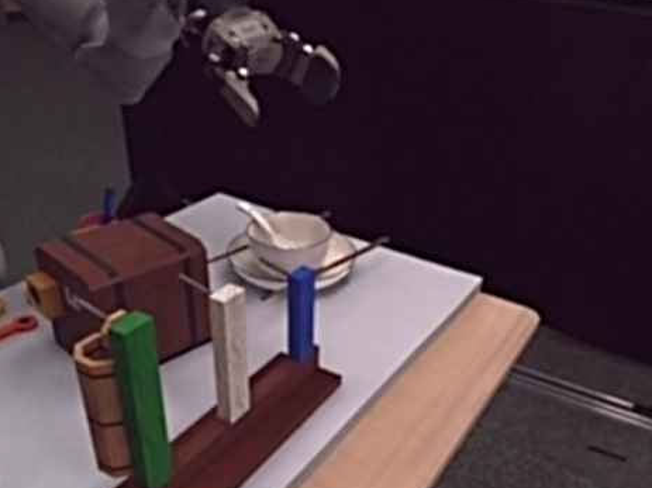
Q: What's the camera's distance to the surface at column 533, row 245 (m)? Leave out the unit.
A: 1.96
Q: Tell me how far into the scene the surface at column 176, row 6 sits, measured from the camera. [m] Leave out the unit.
A: 0.72
Q: Which has more distance from the camera: the surface at column 149, row 416 or the surface at column 324, row 253?
A: surface at column 324, row 253
Q: Give the depth of the surface at column 152, row 118 relative to the camera. [m] Leave out the unit.
A: 2.13
Q: Along the viewing direction, how far away is the surface at column 165, row 210 (m)? Leave out the unit.
A: 2.28
Q: So how far away from us is the surface at column 359, row 9 in this picture (m)? Leave out the unit.
A: 2.10
Q: Find the real distance, not the image one, between the surface at column 359, row 9 and the surface at column 165, row 210. [m] Leave out the unit.
A: 0.90
